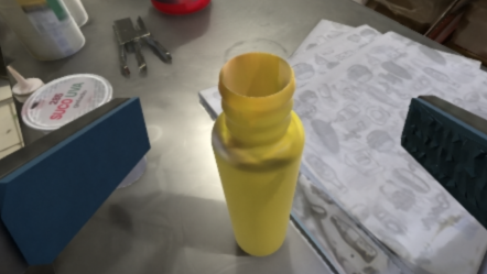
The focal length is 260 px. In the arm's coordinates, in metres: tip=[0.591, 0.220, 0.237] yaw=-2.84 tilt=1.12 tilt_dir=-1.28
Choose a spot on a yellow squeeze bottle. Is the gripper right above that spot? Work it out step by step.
Yellow squeeze bottle: at (247, 151)
Going straight down, the gripper lands at: (266, 264)
Error right in the picture: about -0.012 m
Error up in the picture: about 0.014 m
Picture right, in the arm's axes = (cos(yaw), sin(yaw)) = (cos(-2.84), sin(-2.84)) = (-0.955, -0.297)
Picture up, in the arm's axes = (-sin(yaw), cos(yaw)) = (0.297, -0.955)
Move = error right * picture right + error up * picture up = -0.012 * (-0.955, -0.297) + 0.014 * (0.297, -0.955) = (0.016, -0.010) m
New position = tip + move = (0.591, 0.220) + (0.016, -0.010) = (0.607, 0.210) m
Length of the move = sqrt(0.016^2 + (-0.010)^2) = 0.019 m
Lined up (within 0.02 m)? 0.019 < 0.02, so yes
